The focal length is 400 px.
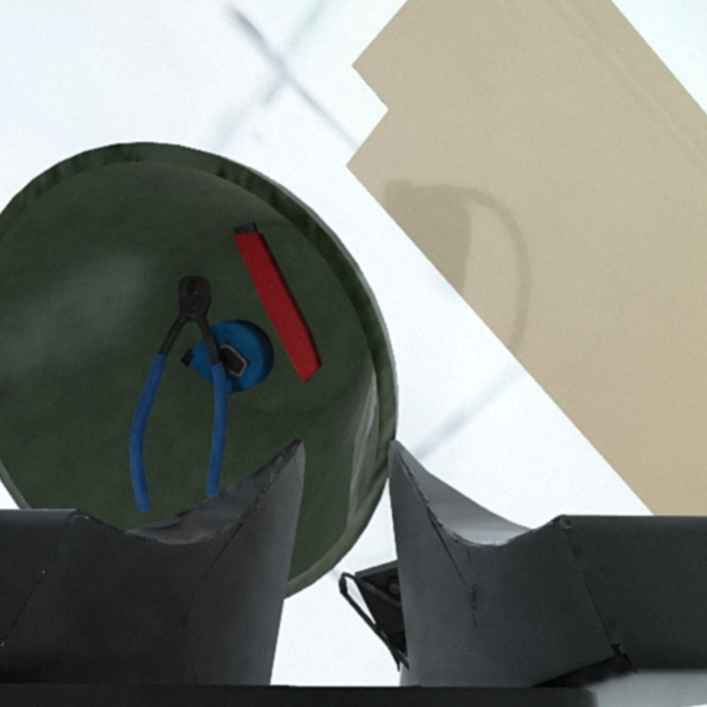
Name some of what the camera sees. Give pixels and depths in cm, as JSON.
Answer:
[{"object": "red utility knife", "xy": [268, 279], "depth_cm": 34.1}, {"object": "blue tape measure", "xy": [237, 360], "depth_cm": 34.4}]

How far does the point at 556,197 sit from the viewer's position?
302 millimetres

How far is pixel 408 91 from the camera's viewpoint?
0.31 m

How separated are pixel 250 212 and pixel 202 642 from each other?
298 millimetres

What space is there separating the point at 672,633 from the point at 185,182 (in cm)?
25.5

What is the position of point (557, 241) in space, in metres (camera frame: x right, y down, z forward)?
(0.156, -0.084, 0.306)

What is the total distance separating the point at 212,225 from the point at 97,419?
17.0 cm

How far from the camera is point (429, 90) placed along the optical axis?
311 millimetres

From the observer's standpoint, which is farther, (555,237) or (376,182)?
(376,182)

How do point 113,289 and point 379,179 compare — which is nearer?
point 113,289

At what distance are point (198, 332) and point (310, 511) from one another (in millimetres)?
216

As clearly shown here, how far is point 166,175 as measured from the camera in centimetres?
21.0

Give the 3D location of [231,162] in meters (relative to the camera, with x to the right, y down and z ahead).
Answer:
(-0.053, -0.082, 0.179)

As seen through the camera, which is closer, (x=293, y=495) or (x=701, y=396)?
(x=293, y=495)

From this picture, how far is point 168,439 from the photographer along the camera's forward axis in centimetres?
31.8

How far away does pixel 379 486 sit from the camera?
18.7cm

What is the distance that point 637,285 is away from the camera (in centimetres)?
29.9

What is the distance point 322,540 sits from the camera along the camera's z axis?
0.21m
